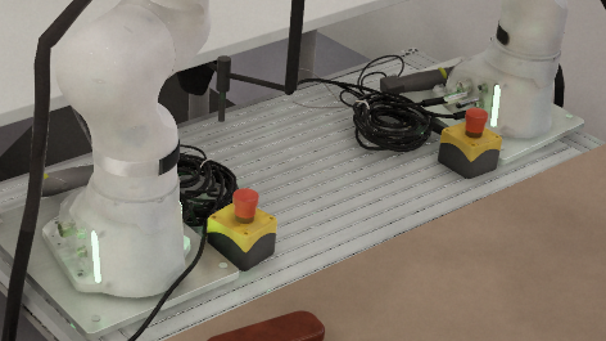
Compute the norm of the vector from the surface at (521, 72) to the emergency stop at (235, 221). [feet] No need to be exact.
2 feet
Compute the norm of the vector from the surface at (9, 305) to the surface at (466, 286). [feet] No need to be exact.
2 feet
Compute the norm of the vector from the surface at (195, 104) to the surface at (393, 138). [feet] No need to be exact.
3 feet
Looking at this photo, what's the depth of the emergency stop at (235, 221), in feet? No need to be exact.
5 feet
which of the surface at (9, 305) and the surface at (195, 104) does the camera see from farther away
The surface at (195, 104)
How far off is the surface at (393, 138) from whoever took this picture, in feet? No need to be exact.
7 feet
